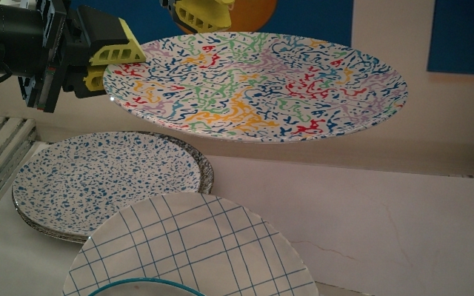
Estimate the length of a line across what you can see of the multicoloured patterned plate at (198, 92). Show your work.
Physical size ≈ 25.2 cm
Edge pixels: (103, 80), (408, 95)
Size in the image = √((408 - 103)² + (95 - 80)²) = 305 px
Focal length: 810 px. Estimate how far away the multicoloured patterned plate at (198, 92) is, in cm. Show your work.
Depth = focal length · physical size / size in the image = 810 · 25.2 / 305 = 66.9 cm
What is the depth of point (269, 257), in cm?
68.5
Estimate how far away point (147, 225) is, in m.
0.723
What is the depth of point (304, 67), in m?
0.734
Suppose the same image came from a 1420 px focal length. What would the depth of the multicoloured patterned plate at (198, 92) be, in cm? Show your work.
Depth = focal length · physical size / size in the image = 1420 · 25.2 / 305 = 117.3 cm
